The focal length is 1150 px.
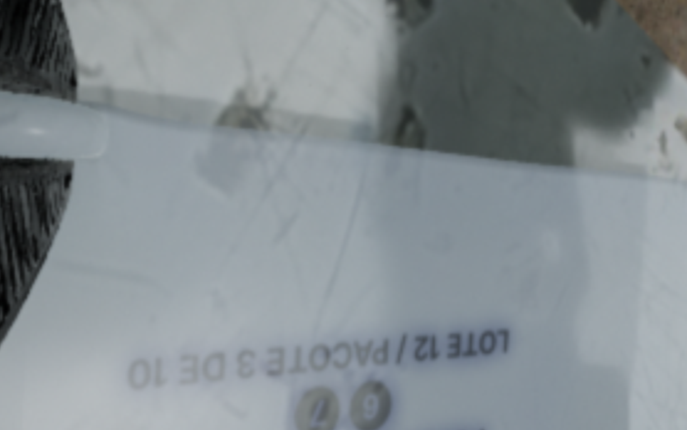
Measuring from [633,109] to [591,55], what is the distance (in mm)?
28

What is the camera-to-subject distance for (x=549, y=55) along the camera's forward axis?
344mm

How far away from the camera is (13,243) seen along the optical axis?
16.8cm

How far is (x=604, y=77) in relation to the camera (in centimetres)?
36.1

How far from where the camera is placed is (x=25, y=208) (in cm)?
17.2

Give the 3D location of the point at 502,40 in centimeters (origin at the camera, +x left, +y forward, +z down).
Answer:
(-4.6, 33.1, -5.0)

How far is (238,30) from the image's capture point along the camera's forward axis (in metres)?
0.276

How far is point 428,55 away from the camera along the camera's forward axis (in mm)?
314

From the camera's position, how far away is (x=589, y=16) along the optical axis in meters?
0.354

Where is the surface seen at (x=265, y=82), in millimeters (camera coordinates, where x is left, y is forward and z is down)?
(18, 282, -31)

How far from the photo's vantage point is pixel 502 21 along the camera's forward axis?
33.1 cm

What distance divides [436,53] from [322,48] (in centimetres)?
3.9

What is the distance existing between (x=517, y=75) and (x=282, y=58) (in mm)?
83

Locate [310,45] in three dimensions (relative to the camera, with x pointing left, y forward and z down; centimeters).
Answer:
(0.8, 28.9, -4.2)

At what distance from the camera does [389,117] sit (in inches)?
12.08
